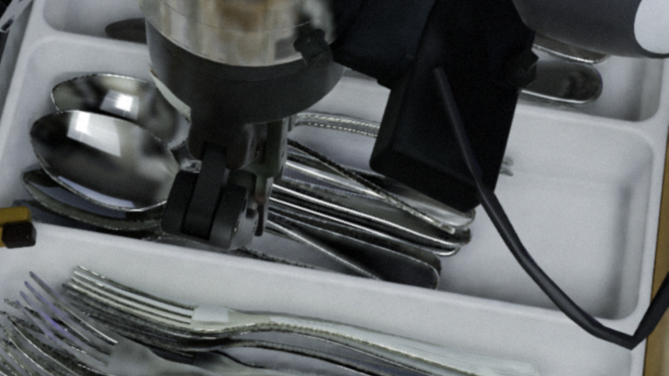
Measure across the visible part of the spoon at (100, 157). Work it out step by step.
Actual span ≈ 3.8 cm
Edges: (84, 196), (118, 118)
Span in the image = √((118 − 84)² + (196 − 118)²) = 85 px
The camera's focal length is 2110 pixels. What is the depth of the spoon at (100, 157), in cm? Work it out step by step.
Depth = focal length × actual span ÷ span in the image = 2110 × 3.8 ÷ 85 = 94.3 cm
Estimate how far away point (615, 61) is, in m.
0.954
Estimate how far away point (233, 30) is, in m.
0.683
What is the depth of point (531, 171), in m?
0.924
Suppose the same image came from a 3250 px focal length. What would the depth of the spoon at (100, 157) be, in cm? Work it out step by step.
Depth = focal length × actual span ÷ span in the image = 3250 × 3.8 ÷ 85 = 145.3 cm
